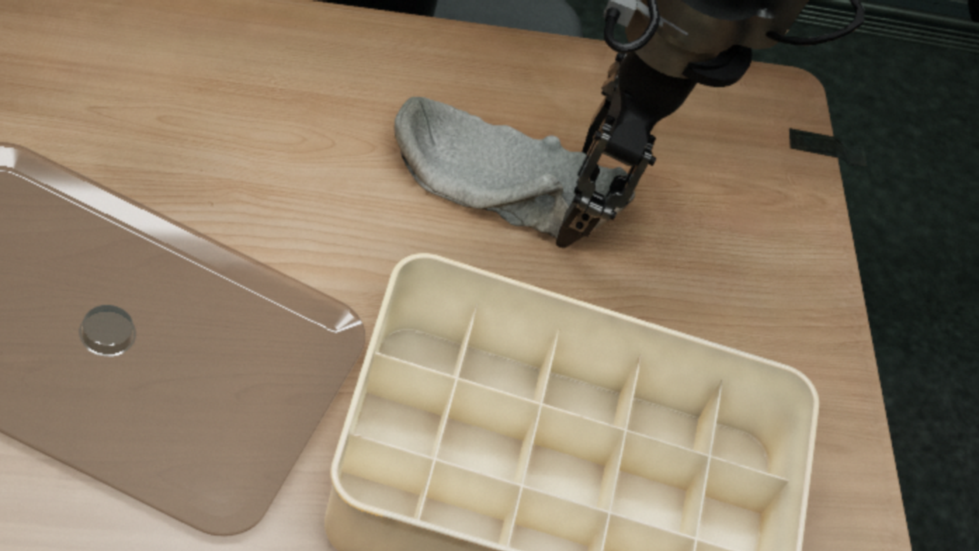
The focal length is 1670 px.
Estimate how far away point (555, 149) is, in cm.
121.7
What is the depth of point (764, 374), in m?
1.090
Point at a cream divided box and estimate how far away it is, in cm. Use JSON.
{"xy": [686, 539], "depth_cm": 103.6}
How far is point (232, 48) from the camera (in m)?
1.224
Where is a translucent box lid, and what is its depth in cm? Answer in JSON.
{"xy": [176, 383], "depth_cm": 106.6}
